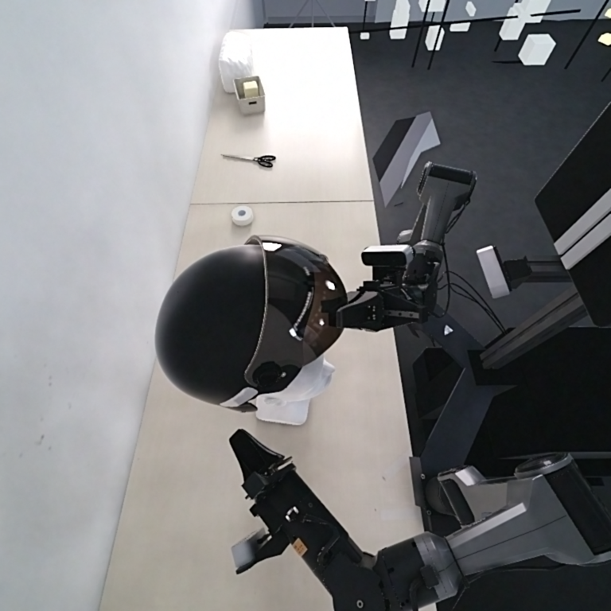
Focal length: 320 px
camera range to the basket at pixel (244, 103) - 142 cm.
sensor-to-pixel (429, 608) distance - 65 cm.
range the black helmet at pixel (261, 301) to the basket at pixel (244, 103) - 140 cm.
